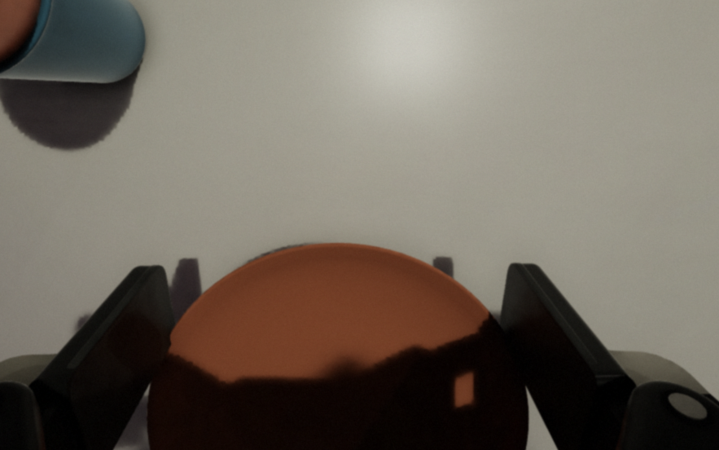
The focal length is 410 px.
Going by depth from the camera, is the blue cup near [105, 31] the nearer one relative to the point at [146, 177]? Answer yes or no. yes
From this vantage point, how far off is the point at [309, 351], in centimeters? 11.2cm
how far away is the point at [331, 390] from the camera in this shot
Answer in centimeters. 11.4cm
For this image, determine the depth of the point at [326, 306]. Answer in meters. 0.109m
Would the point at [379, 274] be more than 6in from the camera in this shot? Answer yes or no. no
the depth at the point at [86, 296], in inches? 5.8in
